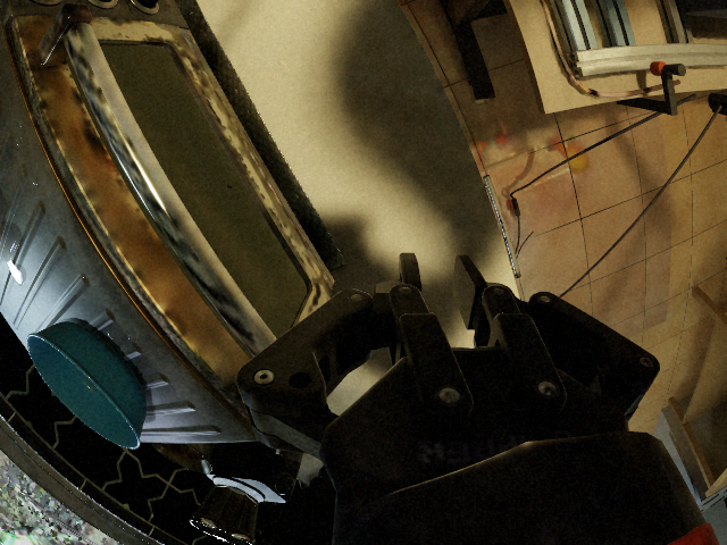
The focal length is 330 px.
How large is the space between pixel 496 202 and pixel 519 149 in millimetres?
849

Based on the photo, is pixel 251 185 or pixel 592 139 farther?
pixel 592 139

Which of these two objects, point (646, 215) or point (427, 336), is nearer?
point (427, 336)

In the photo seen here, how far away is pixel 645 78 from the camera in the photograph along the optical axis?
1.128ft

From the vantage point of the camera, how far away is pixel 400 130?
0.333 metres

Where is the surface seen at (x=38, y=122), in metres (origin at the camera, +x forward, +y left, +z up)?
(0.111, 0.188, 0.087)

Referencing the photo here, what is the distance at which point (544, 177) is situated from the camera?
1.178 m

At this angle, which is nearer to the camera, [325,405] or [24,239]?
[325,405]

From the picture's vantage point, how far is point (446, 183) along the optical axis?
35.6cm

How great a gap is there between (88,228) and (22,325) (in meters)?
0.238

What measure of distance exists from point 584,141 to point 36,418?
176.1 cm

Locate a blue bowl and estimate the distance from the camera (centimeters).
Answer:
(113, 392), 15.6 centimeters

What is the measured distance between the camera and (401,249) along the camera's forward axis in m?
0.404

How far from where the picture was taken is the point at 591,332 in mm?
96

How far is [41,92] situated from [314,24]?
0.895 feet

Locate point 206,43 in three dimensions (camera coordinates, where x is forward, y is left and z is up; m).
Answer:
(0.297, 0.186, 0.270)

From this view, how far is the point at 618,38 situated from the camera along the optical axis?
29.9 centimetres

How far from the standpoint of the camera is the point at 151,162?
0.454 feet
